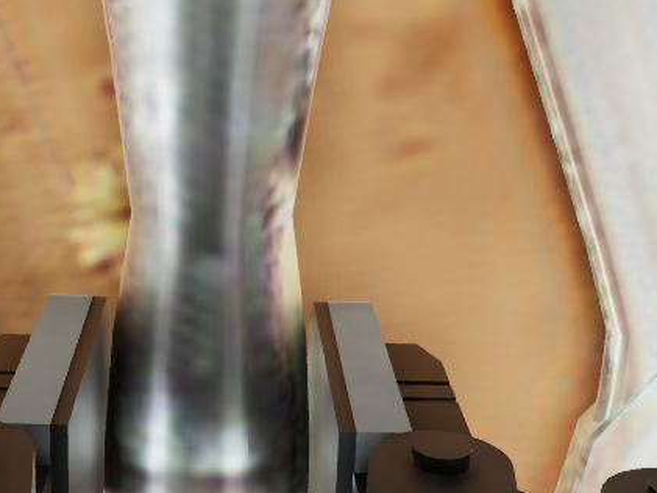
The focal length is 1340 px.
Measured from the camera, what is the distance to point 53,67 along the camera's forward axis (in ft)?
0.553

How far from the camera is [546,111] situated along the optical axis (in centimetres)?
16.9

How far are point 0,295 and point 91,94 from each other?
0.030 metres

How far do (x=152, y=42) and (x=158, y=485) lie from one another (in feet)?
0.157

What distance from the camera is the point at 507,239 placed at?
178mm

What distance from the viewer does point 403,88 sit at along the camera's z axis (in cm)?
17.2

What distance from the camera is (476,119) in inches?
6.83

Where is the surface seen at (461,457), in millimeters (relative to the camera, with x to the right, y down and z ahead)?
(11, 17, 111)

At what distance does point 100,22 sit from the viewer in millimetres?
167

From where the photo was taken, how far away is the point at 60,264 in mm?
176

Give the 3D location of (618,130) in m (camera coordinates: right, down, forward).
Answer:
(0.036, -0.014, 0.168)

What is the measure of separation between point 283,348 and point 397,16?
0.161ft

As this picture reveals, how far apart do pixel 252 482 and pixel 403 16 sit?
6.2 centimetres

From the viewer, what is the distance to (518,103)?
0.569 feet

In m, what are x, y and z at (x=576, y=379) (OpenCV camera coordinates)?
(0.033, 0.018, 0.184)

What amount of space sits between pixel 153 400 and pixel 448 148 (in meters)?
0.055

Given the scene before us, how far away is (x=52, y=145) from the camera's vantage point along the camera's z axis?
171 mm
